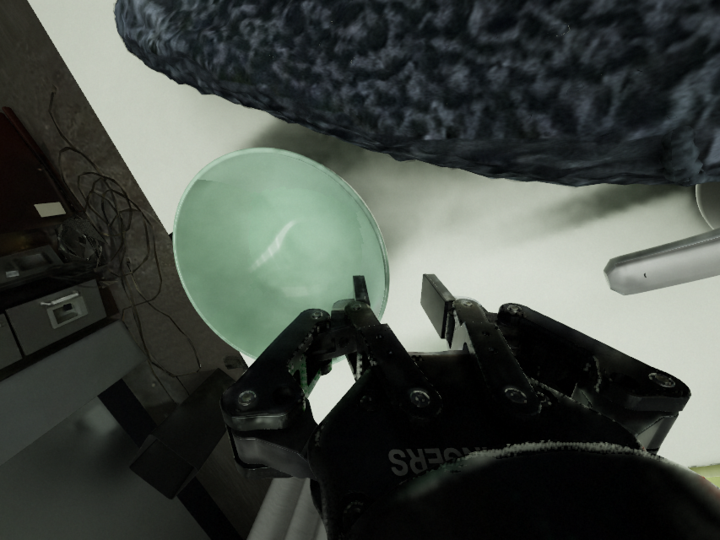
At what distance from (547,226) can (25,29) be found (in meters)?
1.905

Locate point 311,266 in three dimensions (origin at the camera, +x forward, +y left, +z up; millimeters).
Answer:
(267, 49, 4)

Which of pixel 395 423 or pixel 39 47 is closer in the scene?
pixel 395 423

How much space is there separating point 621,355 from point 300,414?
106 millimetres

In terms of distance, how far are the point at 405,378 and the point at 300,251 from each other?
0.668ft

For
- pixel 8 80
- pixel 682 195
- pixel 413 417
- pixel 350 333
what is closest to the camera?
pixel 413 417

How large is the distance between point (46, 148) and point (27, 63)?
0.333m

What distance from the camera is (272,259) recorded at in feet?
0.876

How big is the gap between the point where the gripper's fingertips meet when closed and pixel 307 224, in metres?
0.117

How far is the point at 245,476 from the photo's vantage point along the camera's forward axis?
0.263ft

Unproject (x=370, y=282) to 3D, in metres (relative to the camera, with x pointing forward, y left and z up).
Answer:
(0.225, -0.007, -0.010)

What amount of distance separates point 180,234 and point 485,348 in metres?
0.214

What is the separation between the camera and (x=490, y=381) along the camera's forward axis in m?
0.081

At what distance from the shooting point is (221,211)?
22.0cm

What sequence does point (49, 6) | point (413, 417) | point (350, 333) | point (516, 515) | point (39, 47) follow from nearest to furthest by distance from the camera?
point (516, 515), point (413, 417), point (350, 333), point (49, 6), point (39, 47)

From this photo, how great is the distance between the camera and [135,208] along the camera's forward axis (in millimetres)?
1190

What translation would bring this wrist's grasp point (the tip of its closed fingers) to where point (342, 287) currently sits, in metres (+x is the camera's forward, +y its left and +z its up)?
(0.081, 0.036, -0.003)

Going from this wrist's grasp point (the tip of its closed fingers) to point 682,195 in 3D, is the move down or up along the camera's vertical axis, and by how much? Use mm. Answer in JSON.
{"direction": "up", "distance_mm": 63}

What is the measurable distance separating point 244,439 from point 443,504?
0.058 metres

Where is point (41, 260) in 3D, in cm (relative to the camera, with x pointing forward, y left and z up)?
(122.0, 156.1, 4.7)

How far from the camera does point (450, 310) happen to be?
137 mm

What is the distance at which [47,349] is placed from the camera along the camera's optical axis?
114.6 cm

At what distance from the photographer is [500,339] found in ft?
0.327

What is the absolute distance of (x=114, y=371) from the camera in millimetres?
1371

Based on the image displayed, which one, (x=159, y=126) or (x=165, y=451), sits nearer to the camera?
(x=159, y=126)

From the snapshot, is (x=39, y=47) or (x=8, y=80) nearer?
(x=39, y=47)

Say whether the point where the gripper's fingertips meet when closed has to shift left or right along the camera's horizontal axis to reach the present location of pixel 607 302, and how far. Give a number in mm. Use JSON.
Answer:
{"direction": "right", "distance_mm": 177}
